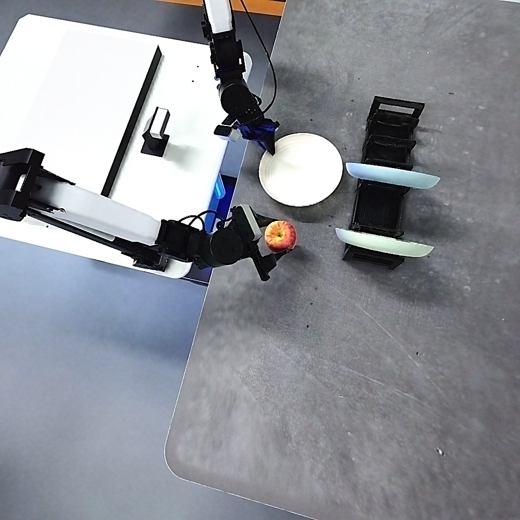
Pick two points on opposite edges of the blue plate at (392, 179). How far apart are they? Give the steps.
Actual size: about 18.0 cm
Opposite edges: (346, 168), (436, 183)
Apparent size = sqrt((436 - 346)^2 + (183 - 168)^2) = 91 px
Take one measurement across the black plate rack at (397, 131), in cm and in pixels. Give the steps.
Actual size: about 11.3 cm
Opposite edges: (365, 129), (411, 136)
Apparent size = sqrt((411 - 365)^2 + (136 - 129)^2) = 47 px
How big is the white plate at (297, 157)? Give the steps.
Actual size: about 19.9 cm
Opposite edges: (258, 169), (342, 169)
Apparent size = 342 - 258 = 84 px
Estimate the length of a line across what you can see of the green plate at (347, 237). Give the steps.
Actual size: about 17.3 cm
Opposite edges: (337, 234), (428, 253)
Apparent size = sqrt((428 - 337)^2 + (253 - 234)^2) = 93 px
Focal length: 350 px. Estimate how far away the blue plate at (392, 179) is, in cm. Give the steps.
Distance from the camera = focal length * actual size / apparent size = 350 * 18.0 / 91 = 69.2 cm
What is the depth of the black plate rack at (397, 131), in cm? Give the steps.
Distance from the camera = focal length * actual size / apparent size = 350 * 11.3 / 47 = 84.1 cm
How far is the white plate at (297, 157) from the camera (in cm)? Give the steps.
Distance from the camera = focal length * actual size / apparent size = 350 * 19.9 / 84 = 82.9 cm
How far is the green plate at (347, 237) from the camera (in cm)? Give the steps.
Distance from the camera = focal length * actual size / apparent size = 350 * 17.3 / 93 = 65.1 cm
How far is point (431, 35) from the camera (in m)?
0.971
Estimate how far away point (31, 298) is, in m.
1.631
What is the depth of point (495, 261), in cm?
80.3
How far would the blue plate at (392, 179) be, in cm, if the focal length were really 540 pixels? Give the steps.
Distance from the camera = focal length * actual size / apparent size = 540 * 18.0 / 91 = 106.8 cm
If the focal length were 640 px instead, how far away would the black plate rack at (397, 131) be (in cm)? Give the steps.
Distance from the camera = focal length * actual size / apparent size = 640 * 11.3 / 47 = 153.9 cm
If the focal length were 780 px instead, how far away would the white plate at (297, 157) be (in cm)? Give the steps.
Distance from the camera = focal length * actual size / apparent size = 780 * 19.9 / 84 = 184.8 cm
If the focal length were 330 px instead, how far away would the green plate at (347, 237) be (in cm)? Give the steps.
Distance from the camera = focal length * actual size / apparent size = 330 * 17.3 / 93 = 61.4 cm
